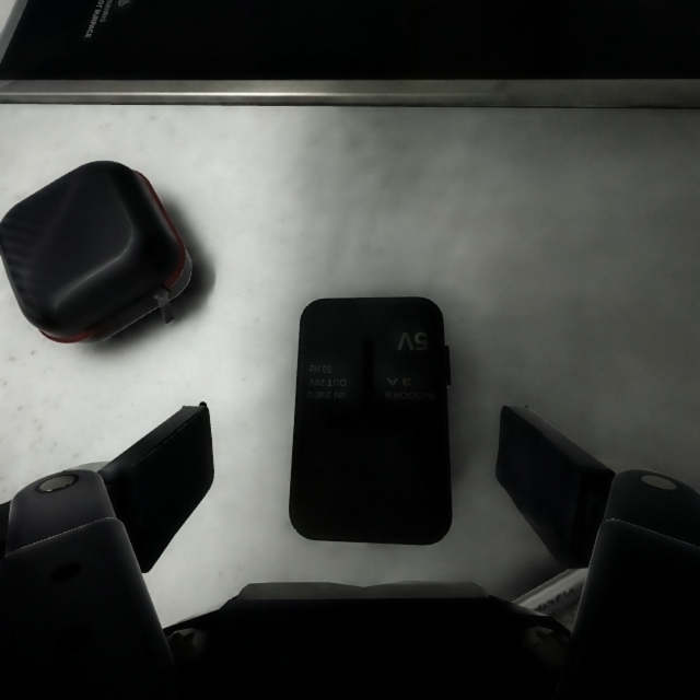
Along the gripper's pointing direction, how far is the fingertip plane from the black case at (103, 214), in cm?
Approx. 4.5 centimeters.
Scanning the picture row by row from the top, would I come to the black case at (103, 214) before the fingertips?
Yes.
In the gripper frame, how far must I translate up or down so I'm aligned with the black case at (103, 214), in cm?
Up: 7.3 centimeters.
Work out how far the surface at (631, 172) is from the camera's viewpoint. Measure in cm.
Approx. 16.7 centimeters.
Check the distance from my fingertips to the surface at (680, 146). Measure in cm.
Approx. 20.1 centimeters.
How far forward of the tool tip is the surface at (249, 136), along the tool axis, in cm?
Approx. 10.1 centimeters.
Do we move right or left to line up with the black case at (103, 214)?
Left.
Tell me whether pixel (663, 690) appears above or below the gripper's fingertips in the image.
Below.
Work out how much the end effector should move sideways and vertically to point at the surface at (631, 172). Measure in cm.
Right: 13.0 centimeters, up: 9.6 centimeters.
